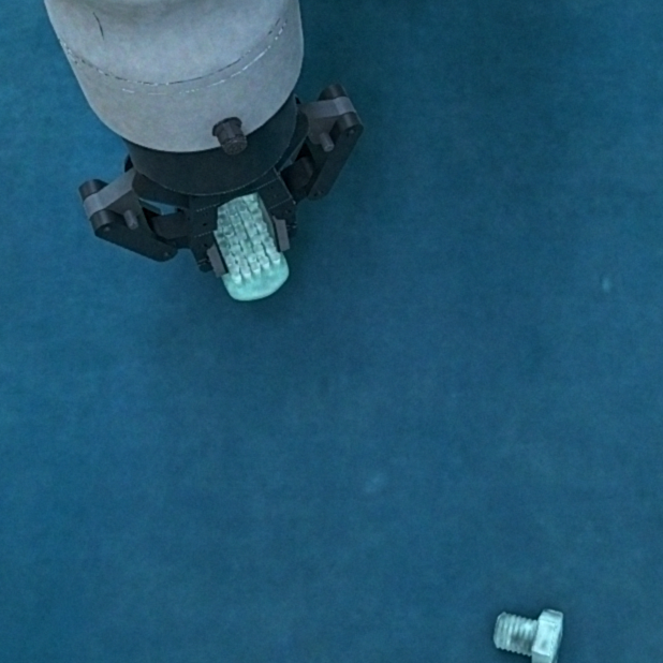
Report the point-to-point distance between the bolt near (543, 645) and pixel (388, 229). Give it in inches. 10.0
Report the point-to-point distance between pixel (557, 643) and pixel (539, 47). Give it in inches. 14.4
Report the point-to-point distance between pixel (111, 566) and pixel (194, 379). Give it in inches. 4.5
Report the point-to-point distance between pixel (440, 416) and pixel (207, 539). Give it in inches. 5.7
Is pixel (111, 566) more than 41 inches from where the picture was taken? no
